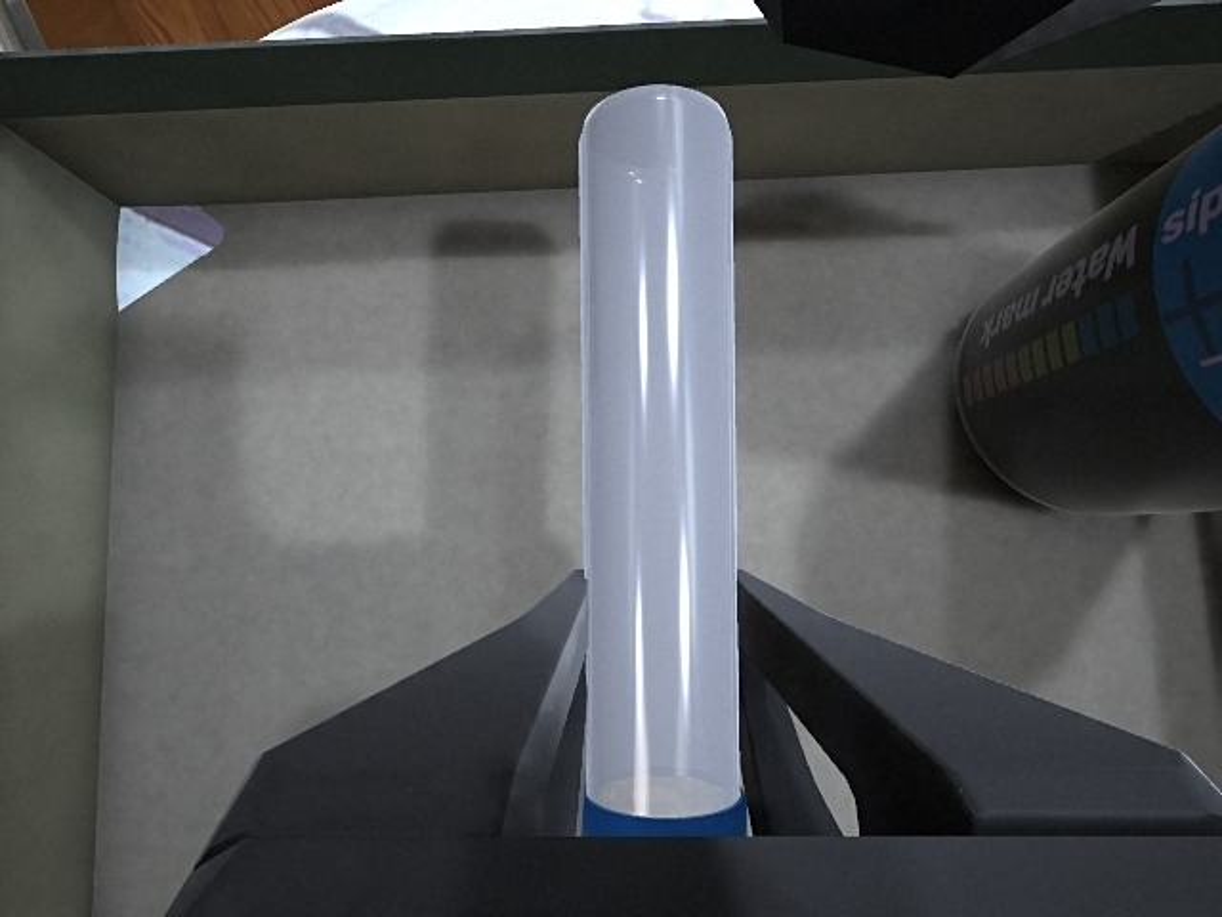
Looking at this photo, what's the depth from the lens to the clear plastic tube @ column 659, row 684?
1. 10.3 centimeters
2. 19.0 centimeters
1. 10.3 centimeters
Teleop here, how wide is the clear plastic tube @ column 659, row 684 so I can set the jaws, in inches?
0.9 inches
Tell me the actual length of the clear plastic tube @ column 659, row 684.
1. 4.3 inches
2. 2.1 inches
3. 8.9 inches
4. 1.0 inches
1. 4.3 inches
